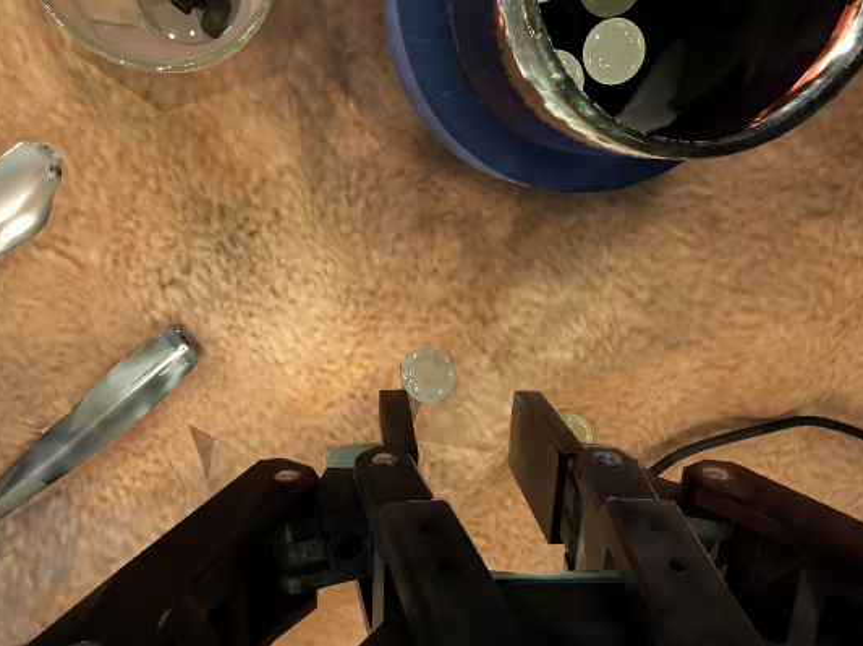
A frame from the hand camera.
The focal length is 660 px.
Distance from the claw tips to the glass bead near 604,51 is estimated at 11.3 centimeters.
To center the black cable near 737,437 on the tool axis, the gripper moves 10.2 centimeters right and 2.3 centimeters down.
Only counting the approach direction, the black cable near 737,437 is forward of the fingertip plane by 3.7 centimeters.
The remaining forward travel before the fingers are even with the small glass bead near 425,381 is 4.6 centimeters.
